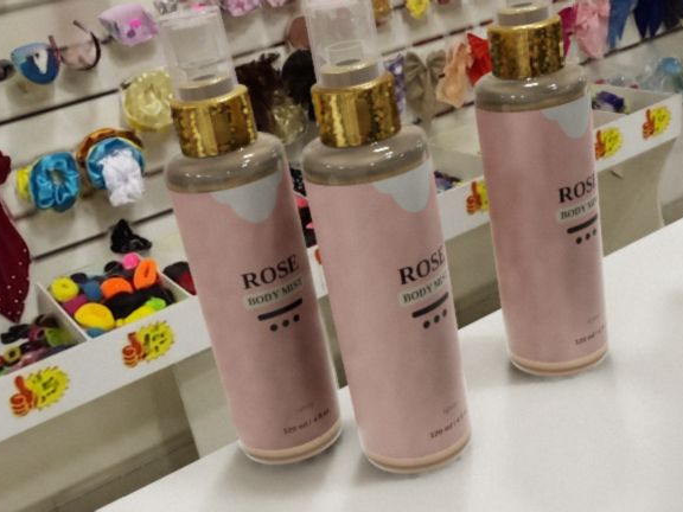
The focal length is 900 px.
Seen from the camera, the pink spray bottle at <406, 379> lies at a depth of 11.8 in.
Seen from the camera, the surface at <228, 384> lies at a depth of 13.0 in.
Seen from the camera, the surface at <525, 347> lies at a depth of 14.0 in.
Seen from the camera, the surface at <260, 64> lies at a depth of 82.1 in.
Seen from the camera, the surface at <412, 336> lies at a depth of 11.6 in.
